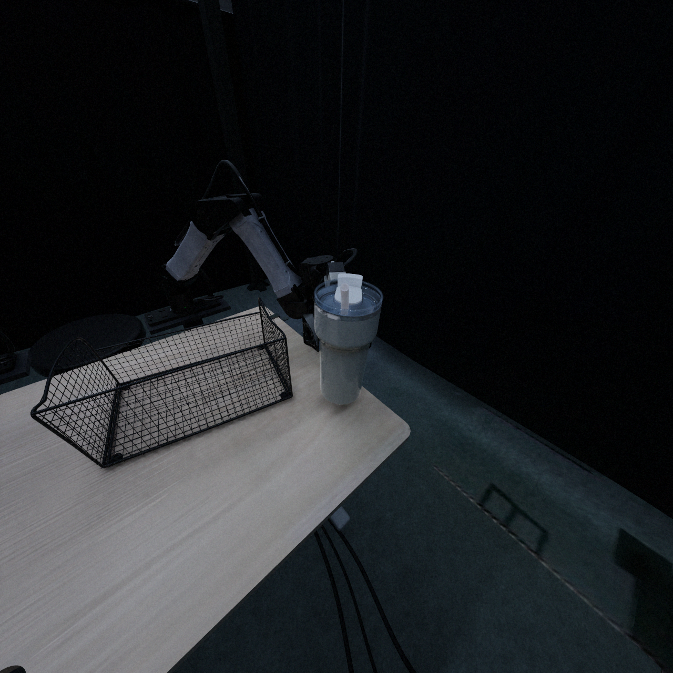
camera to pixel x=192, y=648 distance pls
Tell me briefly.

I'd say 0.27 m.

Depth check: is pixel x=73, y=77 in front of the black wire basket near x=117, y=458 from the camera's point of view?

no

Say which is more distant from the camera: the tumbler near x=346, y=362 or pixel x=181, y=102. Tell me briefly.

Pixel x=181, y=102 is the farther one.

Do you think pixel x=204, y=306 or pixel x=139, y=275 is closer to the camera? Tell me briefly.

Pretty sure it's pixel x=204, y=306.

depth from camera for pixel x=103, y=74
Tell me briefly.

It's about 1.26 m away.

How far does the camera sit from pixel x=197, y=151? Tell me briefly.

It's about 1.64 m away.

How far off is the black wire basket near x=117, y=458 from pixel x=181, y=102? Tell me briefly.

Close to 1.98 m.

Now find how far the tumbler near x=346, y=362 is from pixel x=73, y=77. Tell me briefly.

It comes to 2.01 m.

